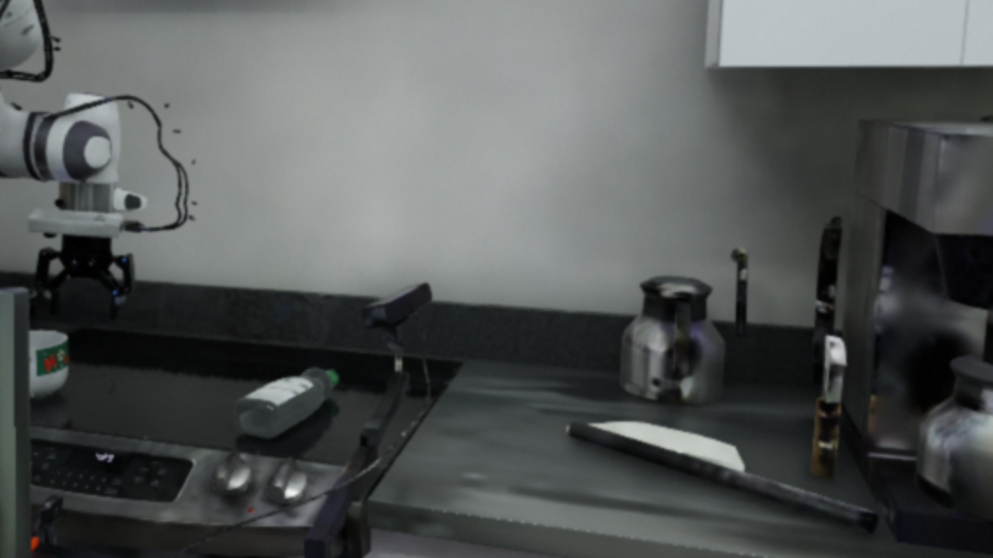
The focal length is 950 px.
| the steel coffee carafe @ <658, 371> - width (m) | 0.16 |
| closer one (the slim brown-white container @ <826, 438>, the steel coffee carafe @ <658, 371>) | slim brown-white container |
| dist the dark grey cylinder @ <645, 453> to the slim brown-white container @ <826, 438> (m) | 0.22 |
